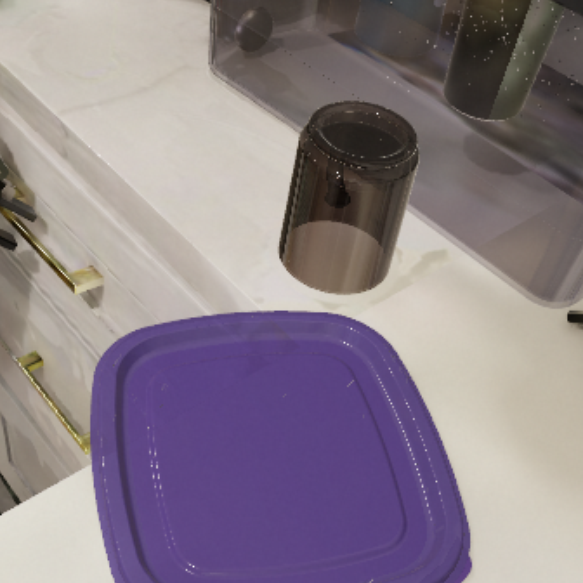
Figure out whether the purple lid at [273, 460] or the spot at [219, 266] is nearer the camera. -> The purple lid at [273, 460]
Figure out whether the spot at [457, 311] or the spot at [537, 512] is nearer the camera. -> The spot at [537, 512]
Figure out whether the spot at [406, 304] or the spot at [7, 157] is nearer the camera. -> The spot at [406, 304]
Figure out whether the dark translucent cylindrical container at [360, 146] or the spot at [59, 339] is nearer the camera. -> The dark translucent cylindrical container at [360, 146]
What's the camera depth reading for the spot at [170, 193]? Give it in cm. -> 56.5 centimeters
